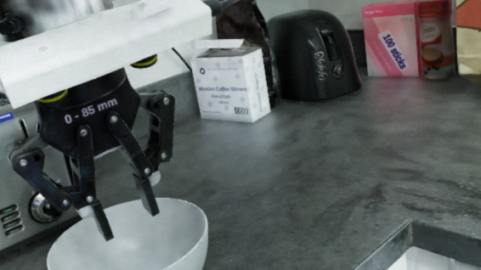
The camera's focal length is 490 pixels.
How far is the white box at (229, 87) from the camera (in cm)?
103.9
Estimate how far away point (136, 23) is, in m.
0.30
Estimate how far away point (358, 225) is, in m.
0.59
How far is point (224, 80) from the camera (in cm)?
103.6
